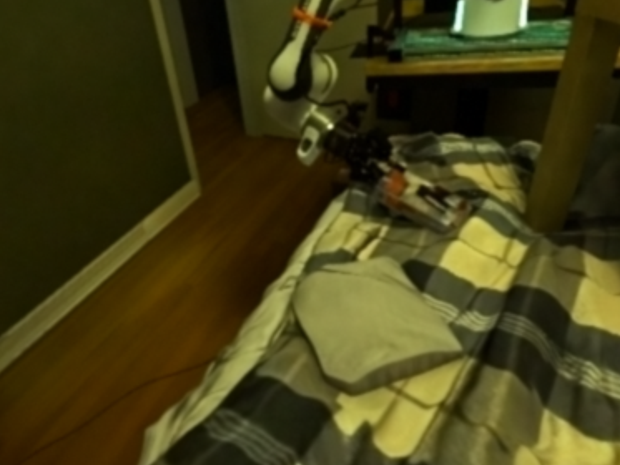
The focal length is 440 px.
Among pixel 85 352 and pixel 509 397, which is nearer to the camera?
pixel 509 397

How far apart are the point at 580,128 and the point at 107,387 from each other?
56.84 inches

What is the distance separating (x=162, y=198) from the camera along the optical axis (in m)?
2.125

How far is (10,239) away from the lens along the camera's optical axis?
1.420 metres

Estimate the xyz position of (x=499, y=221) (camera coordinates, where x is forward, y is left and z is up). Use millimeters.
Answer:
(853, -340, 28)

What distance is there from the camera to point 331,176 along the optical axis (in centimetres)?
244.9

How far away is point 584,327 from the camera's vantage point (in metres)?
0.654

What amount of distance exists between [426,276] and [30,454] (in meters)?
1.240

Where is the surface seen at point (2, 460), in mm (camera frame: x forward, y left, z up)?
(1217, 883, -640)

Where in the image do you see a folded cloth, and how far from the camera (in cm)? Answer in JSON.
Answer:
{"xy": [369, 329], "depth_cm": 60.0}

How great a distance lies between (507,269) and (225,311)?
112.5cm

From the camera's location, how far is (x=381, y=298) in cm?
64.5

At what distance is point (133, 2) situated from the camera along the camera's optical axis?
1.703 meters

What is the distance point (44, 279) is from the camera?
158.0 cm

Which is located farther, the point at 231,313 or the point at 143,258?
the point at 143,258

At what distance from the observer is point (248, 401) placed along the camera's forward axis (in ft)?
1.817

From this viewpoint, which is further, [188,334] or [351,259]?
[188,334]

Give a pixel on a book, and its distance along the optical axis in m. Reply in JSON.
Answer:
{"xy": [439, 216], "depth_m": 0.835}

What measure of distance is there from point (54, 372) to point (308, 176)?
5.082 feet
